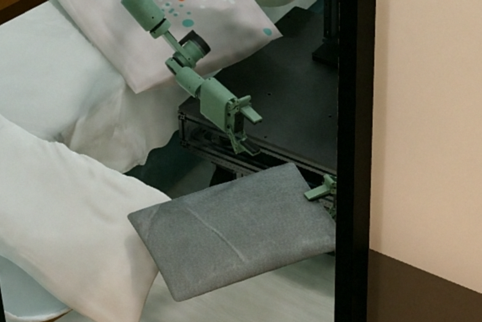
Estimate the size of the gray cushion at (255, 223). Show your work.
Actual size ≈ 38.4 cm
Edge pixels: (152, 258), (320, 202)
Size in pixels = √((320 - 152)² + (258 - 202)²) = 177 px
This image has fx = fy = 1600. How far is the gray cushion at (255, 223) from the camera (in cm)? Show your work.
Distance from the camera = focal length × actual size / size in pixels = 1600 × 38.4 / 177 = 347.1 cm
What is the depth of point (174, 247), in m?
3.355
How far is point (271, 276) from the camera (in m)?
4.206
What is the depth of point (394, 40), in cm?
207.1
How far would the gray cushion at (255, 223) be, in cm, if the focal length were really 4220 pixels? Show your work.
Distance from the camera = focal length × actual size / size in pixels = 4220 × 38.4 / 177 = 915.5 cm
